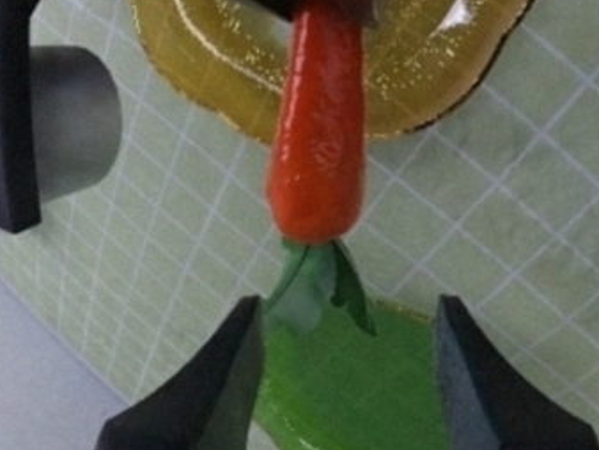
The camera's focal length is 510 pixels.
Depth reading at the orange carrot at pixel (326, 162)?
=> 173 millimetres
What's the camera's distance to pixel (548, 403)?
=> 95 millimetres
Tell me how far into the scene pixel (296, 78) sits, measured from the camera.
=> 167 millimetres
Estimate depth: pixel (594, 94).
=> 222 millimetres
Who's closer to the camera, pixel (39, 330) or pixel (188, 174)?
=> pixel (188, 174)
